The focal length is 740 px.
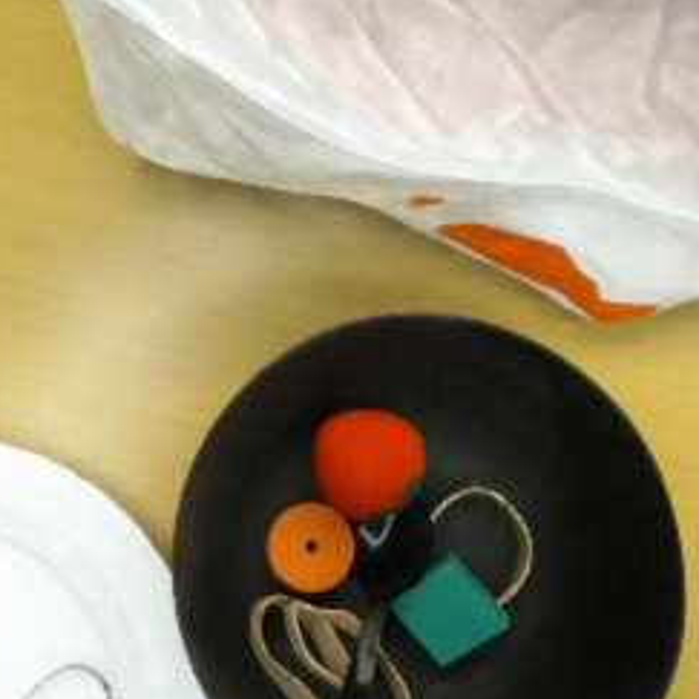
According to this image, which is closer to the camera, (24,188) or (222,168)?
(222,168)

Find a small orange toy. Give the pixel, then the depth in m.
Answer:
(337, 545), 0.291 m

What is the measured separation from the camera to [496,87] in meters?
0.356

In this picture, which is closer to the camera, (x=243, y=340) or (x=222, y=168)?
(x=222, y=168)

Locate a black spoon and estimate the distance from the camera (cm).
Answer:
(392,565), 29.3 cm

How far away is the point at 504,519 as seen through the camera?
1.010ft

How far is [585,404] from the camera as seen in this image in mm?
278

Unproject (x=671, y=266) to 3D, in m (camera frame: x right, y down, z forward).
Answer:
(0.132, -0.033, 0.325)

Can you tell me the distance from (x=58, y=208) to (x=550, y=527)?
25.8 centimetres

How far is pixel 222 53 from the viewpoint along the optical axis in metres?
0.262

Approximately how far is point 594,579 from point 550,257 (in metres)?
0.132

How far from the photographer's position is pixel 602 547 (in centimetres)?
28.7

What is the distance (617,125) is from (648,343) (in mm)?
104

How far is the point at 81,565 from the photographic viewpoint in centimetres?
28.0

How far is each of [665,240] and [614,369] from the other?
0.202 feet

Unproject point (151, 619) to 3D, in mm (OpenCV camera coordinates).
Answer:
(-77, 105, 273)

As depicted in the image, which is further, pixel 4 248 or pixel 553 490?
pixel 4 248

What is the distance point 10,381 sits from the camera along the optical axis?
1.018 feet

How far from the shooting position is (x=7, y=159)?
344mm

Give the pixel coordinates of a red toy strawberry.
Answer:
(346,455)
